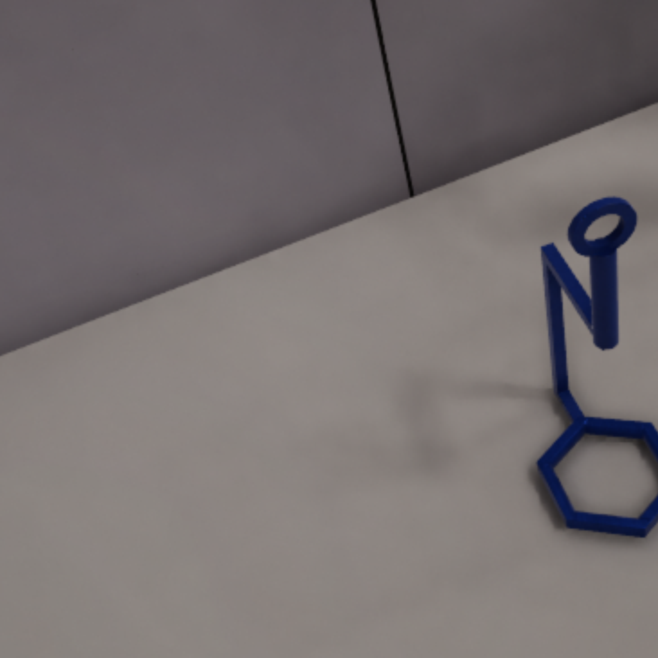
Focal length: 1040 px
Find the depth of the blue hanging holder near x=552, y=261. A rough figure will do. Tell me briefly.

Approximately 46 centimeters.

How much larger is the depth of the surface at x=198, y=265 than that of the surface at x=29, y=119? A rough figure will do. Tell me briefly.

The gap is 11 centimeters.

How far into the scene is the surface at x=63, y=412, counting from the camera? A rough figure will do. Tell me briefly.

Roughly 60 centimeters from the viewpoint.

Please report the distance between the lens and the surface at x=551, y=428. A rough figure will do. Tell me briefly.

53 centimeters from the camera.

